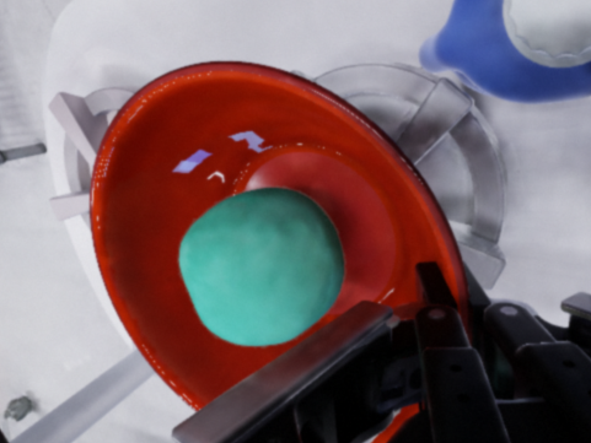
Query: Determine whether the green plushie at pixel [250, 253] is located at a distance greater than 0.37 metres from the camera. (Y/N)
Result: N
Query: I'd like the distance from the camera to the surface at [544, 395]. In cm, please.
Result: 8.5
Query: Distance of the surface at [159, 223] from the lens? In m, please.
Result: 0.219
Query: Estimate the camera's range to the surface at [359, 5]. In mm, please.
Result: 212
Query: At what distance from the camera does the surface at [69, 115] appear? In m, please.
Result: 0.303
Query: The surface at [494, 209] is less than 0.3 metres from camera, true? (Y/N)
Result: Y
